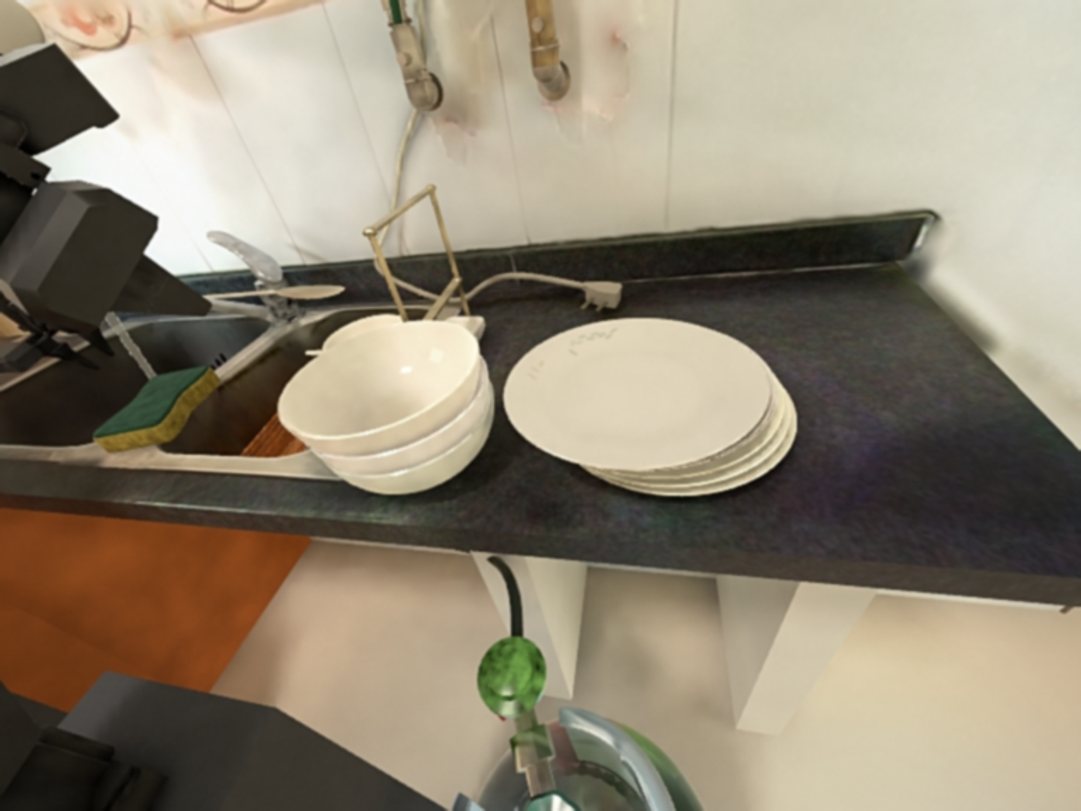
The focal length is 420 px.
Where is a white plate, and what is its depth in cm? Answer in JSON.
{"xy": [608, 376], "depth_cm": 36.0}
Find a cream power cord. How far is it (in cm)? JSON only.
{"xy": [600, 293], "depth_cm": 53.4}
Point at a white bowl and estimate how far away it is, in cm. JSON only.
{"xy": [408, 455], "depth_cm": 29.0}
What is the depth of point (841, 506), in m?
0.288
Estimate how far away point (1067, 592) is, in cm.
24.1
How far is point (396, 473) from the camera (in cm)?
29.7
